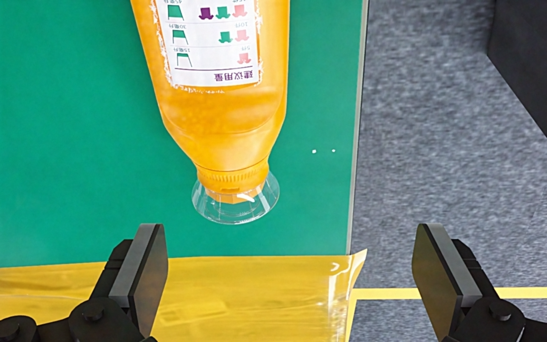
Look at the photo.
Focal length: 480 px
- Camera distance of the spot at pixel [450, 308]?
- Estimated at 13.0 centimeters.
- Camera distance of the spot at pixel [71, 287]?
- Estimated at 46.9 centimeters.
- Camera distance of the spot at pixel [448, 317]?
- Estimated at 13.2 centimeters.
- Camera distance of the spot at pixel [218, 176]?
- Estimated at 30.4 centimeters.
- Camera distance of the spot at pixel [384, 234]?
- Estimated at 144.4 centimeters.
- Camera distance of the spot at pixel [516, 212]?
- Estimated at 137.8 centimeters.
